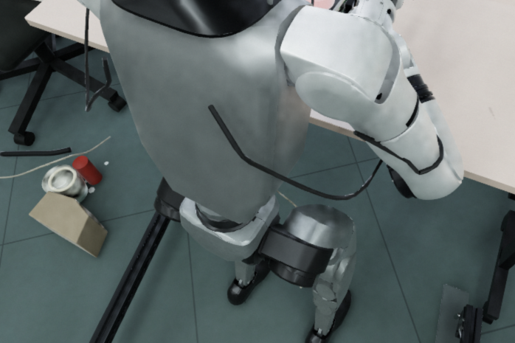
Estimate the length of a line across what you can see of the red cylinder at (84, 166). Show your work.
Actual span ≈ 11.9 cm
Edge pixels: (76, 157), (98, 182)
Span in pixels = √((98 - 76)² + (182 - 157)²) = 33 px
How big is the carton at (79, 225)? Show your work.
Actual span ≈ 22.8 cm
Edge pixels: (41, 199), (103, 241)
Span in pixels = √((103 - 41)² + (241 - 199)²) = 75 px
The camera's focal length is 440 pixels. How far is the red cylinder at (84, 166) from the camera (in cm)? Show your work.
Distance = focal length × actual span / span in pixels = 440 × 11.9 / 33 = 158.7 cm
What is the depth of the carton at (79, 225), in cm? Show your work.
Distance = focal length × actual span / span in pixels = 440 × 22.8 / 75 = 133.8 cm
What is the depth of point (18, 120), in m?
1.59
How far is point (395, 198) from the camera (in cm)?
143.3
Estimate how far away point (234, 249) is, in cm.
63.2
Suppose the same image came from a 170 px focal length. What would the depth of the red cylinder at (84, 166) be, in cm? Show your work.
Distance = focal length × actual span / span in pixels = 170 × 11.9 / 33 = 61.3 cm
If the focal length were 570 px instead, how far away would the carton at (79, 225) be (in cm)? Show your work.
Distance = focal length × actual span / span in pixels = 570 × 22.8 / 75 = 173.3 cm
